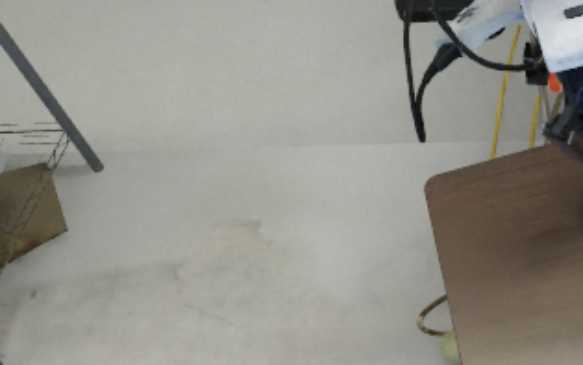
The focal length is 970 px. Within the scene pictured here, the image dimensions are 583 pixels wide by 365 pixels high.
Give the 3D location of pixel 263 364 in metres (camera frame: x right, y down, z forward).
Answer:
(-0.050, 0.330, 1.774)

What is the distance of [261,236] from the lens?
197.9 centimetres

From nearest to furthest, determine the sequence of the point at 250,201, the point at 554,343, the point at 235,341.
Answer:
the point at 554,343
the point at 235,341
the point at 250,201

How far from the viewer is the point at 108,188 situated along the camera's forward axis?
7.300 feet

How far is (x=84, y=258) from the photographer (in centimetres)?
210.4

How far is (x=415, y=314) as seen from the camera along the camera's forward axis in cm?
173.3

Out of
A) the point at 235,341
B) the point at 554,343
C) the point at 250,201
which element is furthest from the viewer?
the point at 250,201

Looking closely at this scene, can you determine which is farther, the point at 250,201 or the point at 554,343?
the point at 250,201

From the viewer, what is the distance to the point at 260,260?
1939mm

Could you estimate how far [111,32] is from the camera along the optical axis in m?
2.621

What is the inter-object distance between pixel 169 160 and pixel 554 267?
4.791 feet

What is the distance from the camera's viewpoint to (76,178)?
7.483ft

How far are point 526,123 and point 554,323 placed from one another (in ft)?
3.850

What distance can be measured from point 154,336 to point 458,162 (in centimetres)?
68.7

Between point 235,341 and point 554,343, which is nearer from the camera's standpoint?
point 554,343

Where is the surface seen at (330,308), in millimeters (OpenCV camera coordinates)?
(72, 234, 1805)

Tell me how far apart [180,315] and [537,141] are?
78.2cm

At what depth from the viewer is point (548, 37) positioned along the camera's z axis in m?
0.680

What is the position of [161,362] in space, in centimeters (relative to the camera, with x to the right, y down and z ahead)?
(-24.2, 33.8, 185.4)

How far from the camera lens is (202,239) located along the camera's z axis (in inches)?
79.77

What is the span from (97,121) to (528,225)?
1.658m

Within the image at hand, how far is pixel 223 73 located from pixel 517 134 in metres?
0.770
